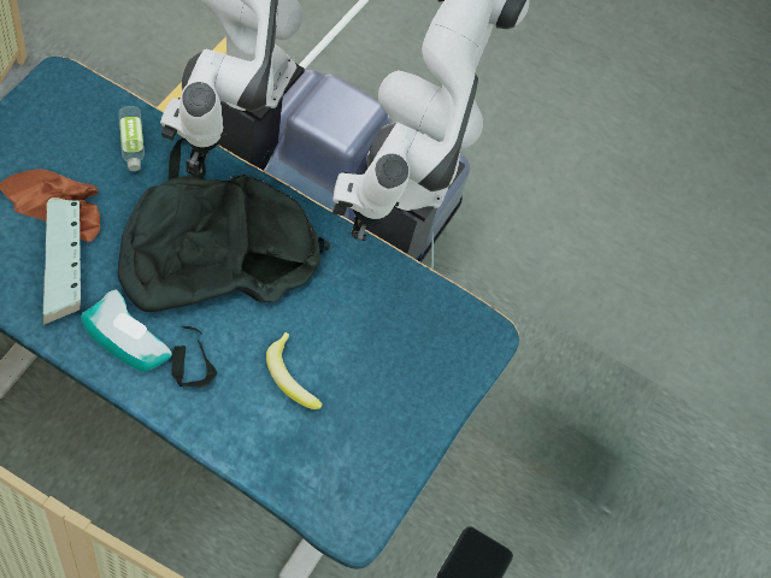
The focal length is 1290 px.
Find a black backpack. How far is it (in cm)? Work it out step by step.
Position in the image: (223, 255)
Endpoints: (134, 207), (285, 293)
Size in the image = sqrt((285 - 134)**2 + (293 - 207)**2) = 174 px
Real size ~ 41.9 cm
Depth = focal length * real size / size in the image = 1290 * 41.9 / 174 = 310.6 cm
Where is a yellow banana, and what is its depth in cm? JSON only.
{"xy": [281, 375], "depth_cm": 296.6}
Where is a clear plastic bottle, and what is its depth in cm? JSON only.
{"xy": [135, 147], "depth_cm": 317.5}
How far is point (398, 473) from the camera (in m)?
2.926
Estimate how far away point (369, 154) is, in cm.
267.1
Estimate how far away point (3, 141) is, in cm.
319.7
